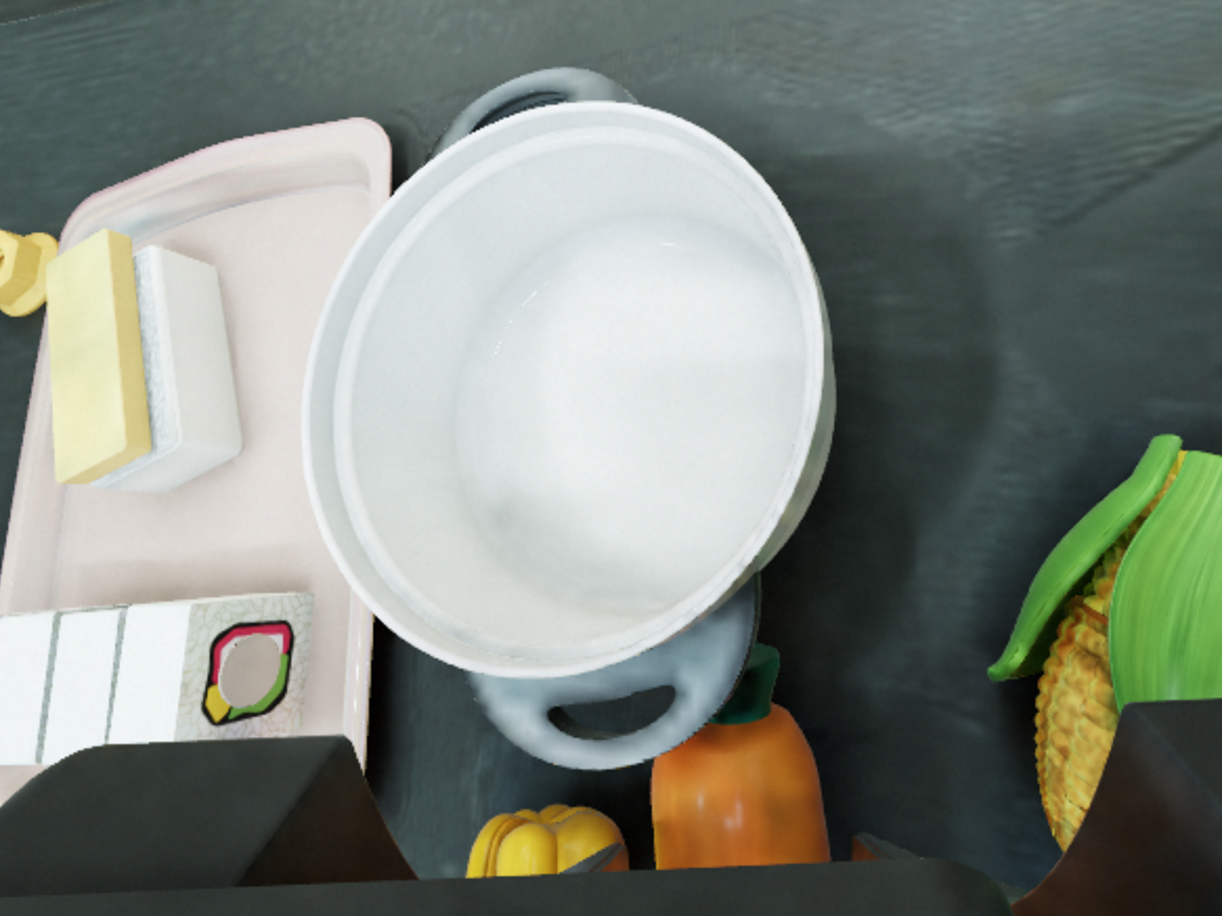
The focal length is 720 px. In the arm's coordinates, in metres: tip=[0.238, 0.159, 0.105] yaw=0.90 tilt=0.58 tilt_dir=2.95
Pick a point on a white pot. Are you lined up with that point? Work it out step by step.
White pot: pixel (669, 374)
Going straight down, the gripper lands at: (771, 811)
Gap right in the image ≈ -0.022 m
Gap up in the image ≈ 0.103 m
Image right, in the arm's axes = (cos(yaw), sin(yaw)) = (cos(0.90), sin(0.90)) = (0.622, 0.783)
Image up, in the arm's axes = (-sin(yaw), cos(yaw)) = (-0.783, 0.622)
Move = gap right × image right + gap up × image up = -0.022 × (0.622, 0.783) + 0.103 × (-0.783, 0.622) = (-0.094, 0.047) m
New position = tip + move = (0.238, 0.159) + (-0.094, 0.047) = (0.144, 0.206) m
Distance to move = √((-0.094)² + 0.047²) = 0.105 m
Lined up (within 0.02 m)? 0.105 ≥ 0.02, so no
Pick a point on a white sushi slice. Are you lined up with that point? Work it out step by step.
White sushi slice: pixel (95, 652)
Going straight down, the gripper lands at: (771, 811)
Gap right in the image ≈ -0.165 m
Gap up in the image ≈ 0.039 m
Image right, in the arm's axes = (cos(yaw), sin(yaw)) = (cos(0.90), sin(0.90)) = (0.622, 0.783)
Image up, in the arm's axes = (-sin(yaw), cos(yaw)) = (-0.783, 0.622)
Move = gap right × image right + gap up × image up = -0.165 × (0.622, 0.783) + 0.039 × (-0.783, 0.622) = (-0.133, -0.105) m
New position = tip + move = (0.238, 0.159) + (-0.133, -0.105) = (0.105, 0.054) m
Distance to move = √((-0.133)² + (-0.105)²) = 0.169 m
Lined up (within 0.02 m)? 0.169 ≥ 0.02, so no
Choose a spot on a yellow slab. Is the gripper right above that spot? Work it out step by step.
Yellow slab: pixel (101, 428)
Going straight down, the gripper lands at: (771, 811)
Gap right in the image ≈ -0.184 m
Gap up in the image ≈ 0.098 m
Image right, in the arm's axes = (cos(yaw), sin(yaw)) = (cos(0.90), sin(0.90)) = (0.622, 0.783)
Image up, in the arm's axes = (-sin(yaw), cos(yaw)) = (-0.783, 0.622)
Move = gap right × image right + gap up × image up = -0.184 × (0.622, 0.783) + 0.098 × (-0.783, 0.622) = (-0.191, -0.083) m
New position = tip + move = (0.238, 0.159) + (-0.191, -0.083) = (0.047, 0.076) m
Distance to move = √((-0.191)² + (-0.083)²) = 0.208 m
Lined up (within 0.02 m)? 0.208 ≥ 0.02, so no
